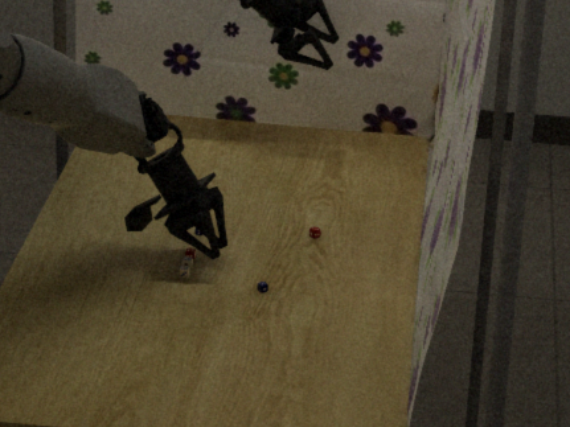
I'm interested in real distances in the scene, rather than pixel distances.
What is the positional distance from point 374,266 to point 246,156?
42.8 cm

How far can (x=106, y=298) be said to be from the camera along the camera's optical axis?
2.668 meters

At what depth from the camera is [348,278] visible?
9.013ft

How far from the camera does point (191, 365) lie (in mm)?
2510

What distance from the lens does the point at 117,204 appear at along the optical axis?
2941 millimetres

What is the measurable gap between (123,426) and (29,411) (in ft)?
0.412

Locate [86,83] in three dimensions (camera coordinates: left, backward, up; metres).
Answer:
(0.267, -2.507, 0.175)

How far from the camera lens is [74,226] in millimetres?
2866

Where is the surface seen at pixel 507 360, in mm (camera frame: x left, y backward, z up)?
(-258, -2160, -171)

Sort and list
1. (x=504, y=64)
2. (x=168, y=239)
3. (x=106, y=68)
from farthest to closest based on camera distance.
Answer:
1. (x=504, y=64)
2. (x=168, y=239)
3. (x=106, y=68)

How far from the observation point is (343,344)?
8.445ft

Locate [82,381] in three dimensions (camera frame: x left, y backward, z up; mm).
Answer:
(267, -2464, -222)

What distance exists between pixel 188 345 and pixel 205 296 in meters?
0.141

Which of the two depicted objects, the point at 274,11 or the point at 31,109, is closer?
the point at 31,109

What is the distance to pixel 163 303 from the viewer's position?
266.0 cm

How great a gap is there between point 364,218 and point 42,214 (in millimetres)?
502

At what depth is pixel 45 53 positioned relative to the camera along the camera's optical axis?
2.435m

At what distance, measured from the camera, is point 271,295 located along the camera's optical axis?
2692 mm

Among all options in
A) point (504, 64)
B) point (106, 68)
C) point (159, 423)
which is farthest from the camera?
point (504, 64)

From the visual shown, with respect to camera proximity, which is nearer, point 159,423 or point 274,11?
point 159,423

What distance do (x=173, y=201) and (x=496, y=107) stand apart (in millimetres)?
775

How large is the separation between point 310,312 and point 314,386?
0.654ft

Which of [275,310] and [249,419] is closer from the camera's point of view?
[249,419]
